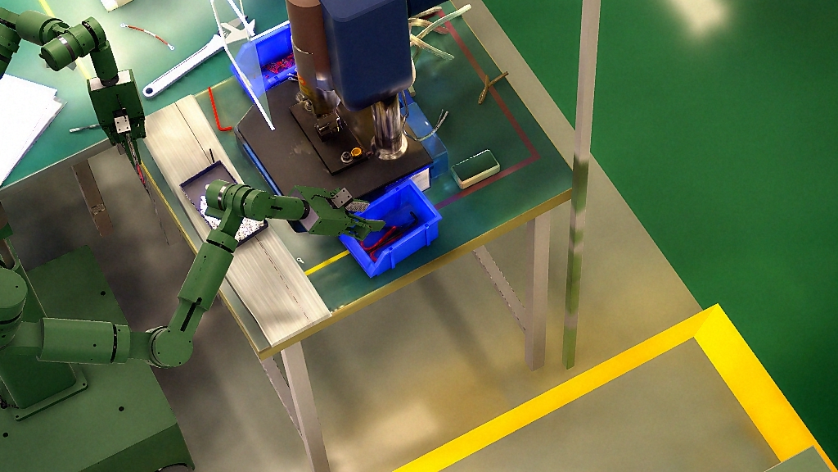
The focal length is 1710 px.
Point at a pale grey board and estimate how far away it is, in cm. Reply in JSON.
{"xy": [293, 303], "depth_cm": 342.3}
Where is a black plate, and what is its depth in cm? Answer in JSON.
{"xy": [339, 142], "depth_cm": 352.1}
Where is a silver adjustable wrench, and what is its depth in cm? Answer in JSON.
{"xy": [177, 73], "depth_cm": 373.3}
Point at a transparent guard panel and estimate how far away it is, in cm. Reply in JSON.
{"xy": [232, 39], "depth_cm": 335.9}
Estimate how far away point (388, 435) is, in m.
4.158
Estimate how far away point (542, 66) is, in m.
4.704
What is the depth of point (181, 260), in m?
4.440
